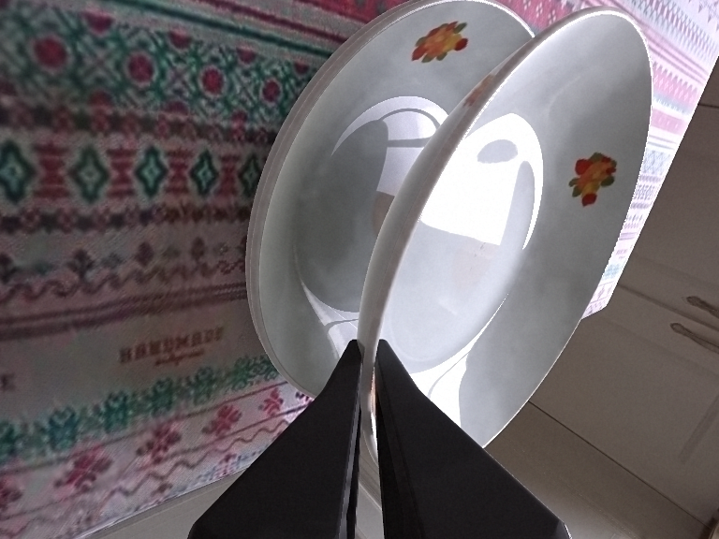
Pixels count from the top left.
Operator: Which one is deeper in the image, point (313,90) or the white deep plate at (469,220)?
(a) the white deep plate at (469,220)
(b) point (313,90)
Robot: a
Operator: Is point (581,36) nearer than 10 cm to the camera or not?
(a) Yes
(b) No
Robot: b
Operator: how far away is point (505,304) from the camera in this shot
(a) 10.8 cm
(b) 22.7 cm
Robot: b
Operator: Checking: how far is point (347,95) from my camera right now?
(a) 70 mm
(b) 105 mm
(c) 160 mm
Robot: c
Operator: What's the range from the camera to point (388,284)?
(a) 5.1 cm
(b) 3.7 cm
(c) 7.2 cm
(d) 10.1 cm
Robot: d
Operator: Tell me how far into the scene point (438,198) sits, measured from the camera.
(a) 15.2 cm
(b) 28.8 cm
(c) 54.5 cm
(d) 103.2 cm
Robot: a
